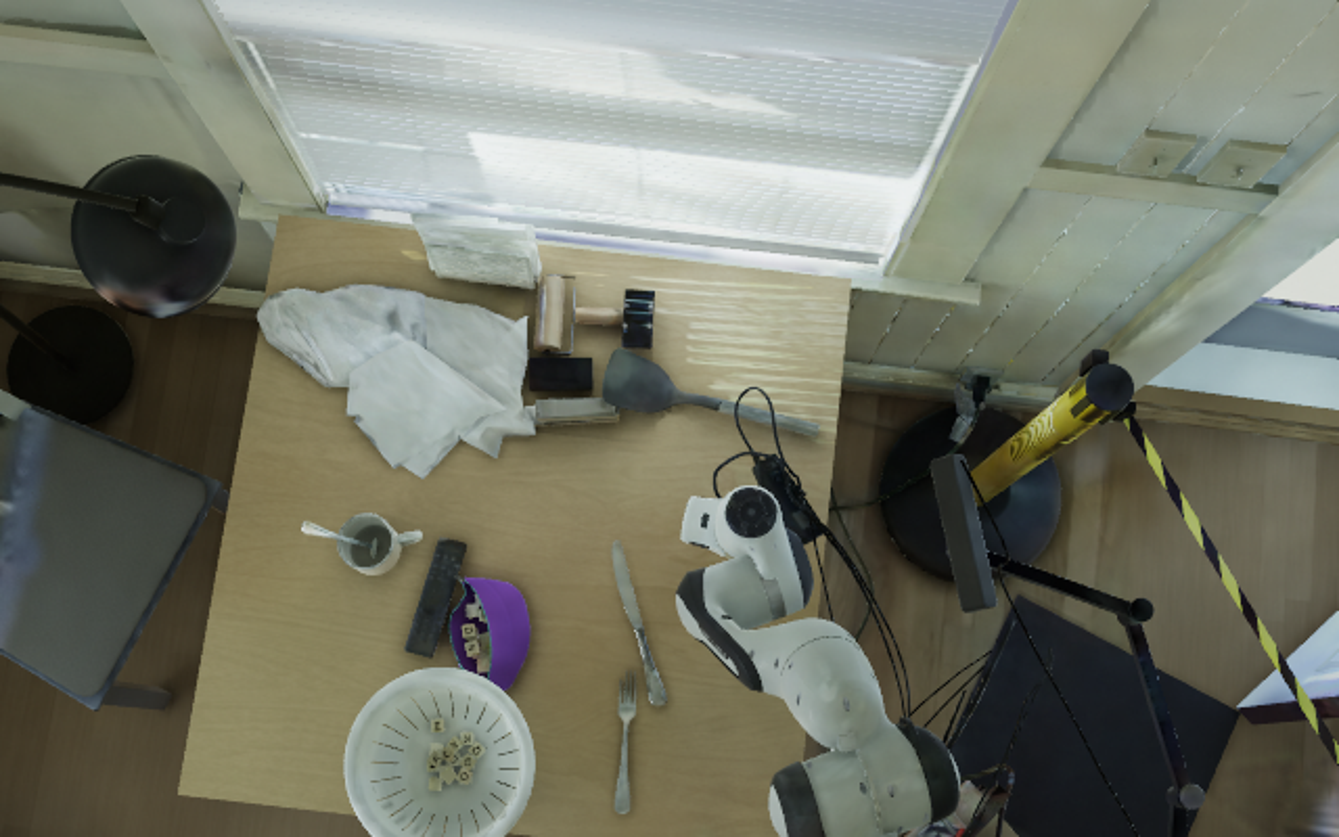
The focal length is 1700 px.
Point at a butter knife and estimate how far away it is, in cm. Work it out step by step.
Location: (620, 561)
Opposite edges: (614, 542), (660, 707)
Span in the image = sqrt((660 - 614)^2 + (707 - 542)^2) = 171 px
Real span: about 25.6 cm
Distance from the camera = focal length * real span / span in the image = 1700 * 25.6 / 171 = 254.5 cm
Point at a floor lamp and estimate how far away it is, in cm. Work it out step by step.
Location: (166, 229)
Opposite edges: (77, 261), (184, 163)
Span in the image = sqrt((184 - 77)^2 + (261 - 163)^2) = 145 px
Real span: about 17.8 cm
Distance from the camera = focal length * real span / span in the image = 1700 * 17.8 / 145 = 208.7 cm
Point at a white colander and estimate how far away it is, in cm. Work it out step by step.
Location: (358, 752)
Opposite edges: (345, 752), (533, 752)
Span in the image = 533 - 345 = 188 px
Real span: about 25.9 cm
Distance from the camera = focal length * real span / span in the image = 1700 * 25.9 / 188 = 234.2 cm
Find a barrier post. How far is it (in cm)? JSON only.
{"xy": [1032, 473], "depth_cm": 333.3}
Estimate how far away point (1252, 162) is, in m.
2.074
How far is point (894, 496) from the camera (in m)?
3.332
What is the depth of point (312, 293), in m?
2.641
